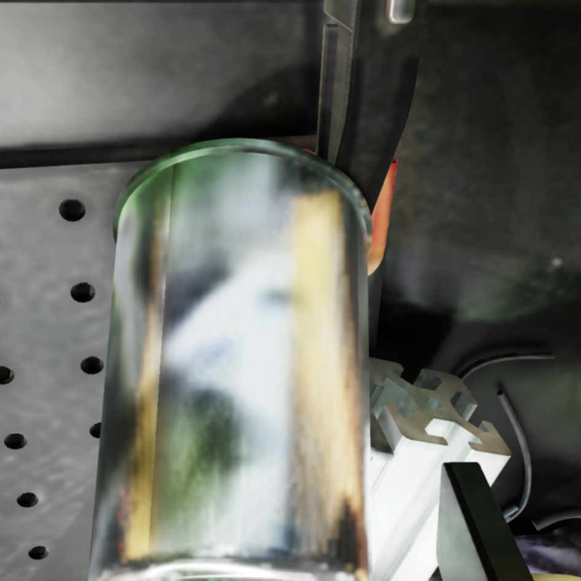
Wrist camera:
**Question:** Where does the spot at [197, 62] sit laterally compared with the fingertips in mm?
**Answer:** 9 millimetres left

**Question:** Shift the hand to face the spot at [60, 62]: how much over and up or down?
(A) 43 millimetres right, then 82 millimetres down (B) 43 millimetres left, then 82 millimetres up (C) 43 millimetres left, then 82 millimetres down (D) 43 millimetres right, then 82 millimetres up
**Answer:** B

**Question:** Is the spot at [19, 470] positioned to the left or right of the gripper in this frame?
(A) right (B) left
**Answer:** B

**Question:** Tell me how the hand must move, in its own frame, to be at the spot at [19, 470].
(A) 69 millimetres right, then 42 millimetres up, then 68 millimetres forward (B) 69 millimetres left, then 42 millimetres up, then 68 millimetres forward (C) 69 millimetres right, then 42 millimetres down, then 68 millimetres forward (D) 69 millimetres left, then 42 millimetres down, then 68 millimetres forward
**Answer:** D

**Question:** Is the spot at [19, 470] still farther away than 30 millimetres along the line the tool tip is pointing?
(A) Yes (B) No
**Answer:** A

